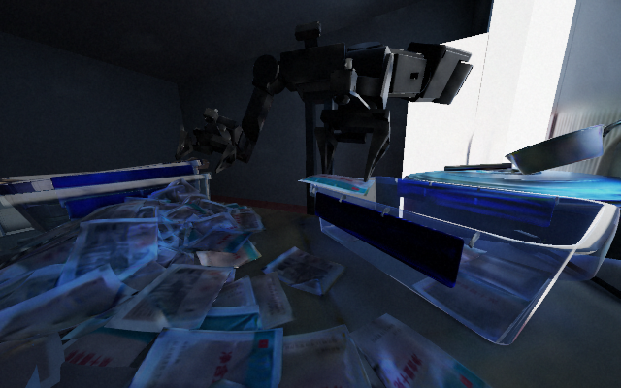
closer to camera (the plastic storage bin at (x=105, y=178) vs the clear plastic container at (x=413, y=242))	clear plastic container
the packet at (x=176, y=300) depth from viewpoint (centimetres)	19
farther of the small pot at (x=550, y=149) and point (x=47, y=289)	small pot at (x=550, y=149)
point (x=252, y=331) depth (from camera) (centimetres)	17
